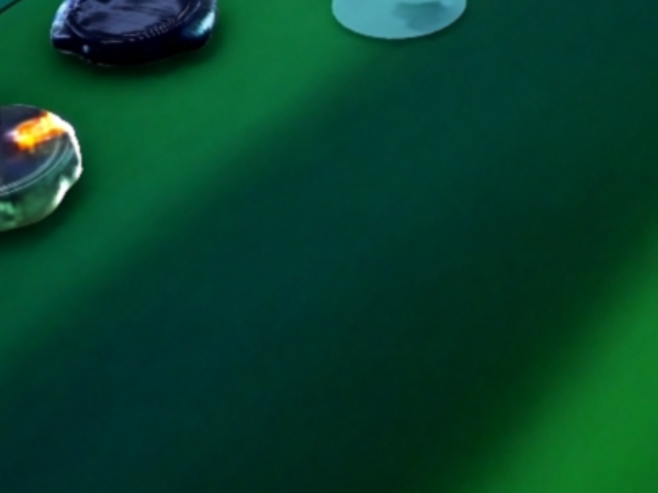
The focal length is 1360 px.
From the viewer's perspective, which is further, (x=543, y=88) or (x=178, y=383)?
(x=543, y=88)

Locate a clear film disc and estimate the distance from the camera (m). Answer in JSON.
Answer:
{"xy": [386, 10], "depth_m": 0.442}

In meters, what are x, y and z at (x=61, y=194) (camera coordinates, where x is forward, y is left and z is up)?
(0.373, 0.074, 0.014)

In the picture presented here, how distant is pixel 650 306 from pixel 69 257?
0.150 metres

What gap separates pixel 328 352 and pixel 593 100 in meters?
0.125

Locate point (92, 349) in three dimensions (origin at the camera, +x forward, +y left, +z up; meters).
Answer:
(0.335, 0.059, -0.025)

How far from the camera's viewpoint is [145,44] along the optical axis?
421mm

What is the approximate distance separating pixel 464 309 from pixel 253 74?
124 mm

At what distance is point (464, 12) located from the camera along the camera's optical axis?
1.448 feet

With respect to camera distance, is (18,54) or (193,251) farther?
(18,54)

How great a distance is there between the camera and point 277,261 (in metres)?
0.355

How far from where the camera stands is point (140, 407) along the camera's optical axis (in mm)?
319

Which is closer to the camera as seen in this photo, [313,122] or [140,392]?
[140,392]

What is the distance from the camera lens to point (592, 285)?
0.341 m

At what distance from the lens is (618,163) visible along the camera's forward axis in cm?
37.7

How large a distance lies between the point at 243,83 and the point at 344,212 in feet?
0.235

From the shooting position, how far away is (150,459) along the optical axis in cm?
30.7

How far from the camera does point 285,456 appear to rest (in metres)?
0.305
